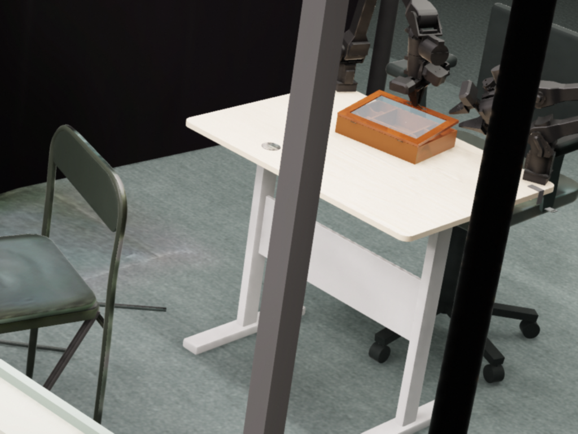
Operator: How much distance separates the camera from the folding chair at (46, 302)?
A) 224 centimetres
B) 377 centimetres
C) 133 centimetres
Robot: B) 377 centimetres
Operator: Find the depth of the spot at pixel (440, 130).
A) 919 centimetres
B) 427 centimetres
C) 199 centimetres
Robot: B) 427 centimetres
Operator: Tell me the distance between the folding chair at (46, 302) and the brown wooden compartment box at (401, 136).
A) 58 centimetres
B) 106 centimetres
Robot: B) 106 centimetres
